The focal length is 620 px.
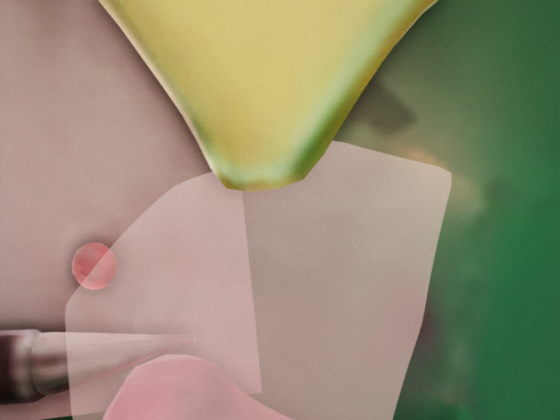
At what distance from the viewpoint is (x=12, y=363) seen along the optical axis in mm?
92

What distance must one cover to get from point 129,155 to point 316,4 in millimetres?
40

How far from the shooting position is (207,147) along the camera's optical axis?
0.07 metres

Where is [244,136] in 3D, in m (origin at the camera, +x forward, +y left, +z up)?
(0.072, 0.004, 0.008)

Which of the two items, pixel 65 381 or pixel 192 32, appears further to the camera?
pixel 65 381

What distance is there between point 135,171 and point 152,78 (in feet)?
0.05

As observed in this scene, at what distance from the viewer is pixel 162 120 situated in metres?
0.09

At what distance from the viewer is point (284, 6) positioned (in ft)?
0.21

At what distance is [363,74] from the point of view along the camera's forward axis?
0.227 feet

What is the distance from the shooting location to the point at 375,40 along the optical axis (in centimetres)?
6.7

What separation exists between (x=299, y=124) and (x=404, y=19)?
0.02 meters

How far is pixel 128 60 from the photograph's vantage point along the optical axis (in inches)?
3.42

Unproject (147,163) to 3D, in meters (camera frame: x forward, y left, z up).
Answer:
(0.092, 0.020, 0.007)

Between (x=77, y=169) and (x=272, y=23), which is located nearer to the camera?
(x=272, y=23)

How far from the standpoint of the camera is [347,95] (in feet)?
0.23

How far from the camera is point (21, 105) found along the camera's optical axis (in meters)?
0.09

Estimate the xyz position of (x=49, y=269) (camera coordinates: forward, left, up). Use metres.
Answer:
(0.098, 0.036, -0.009)

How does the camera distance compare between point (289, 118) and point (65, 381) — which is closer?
point (289, 118)

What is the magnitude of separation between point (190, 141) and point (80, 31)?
21 mm
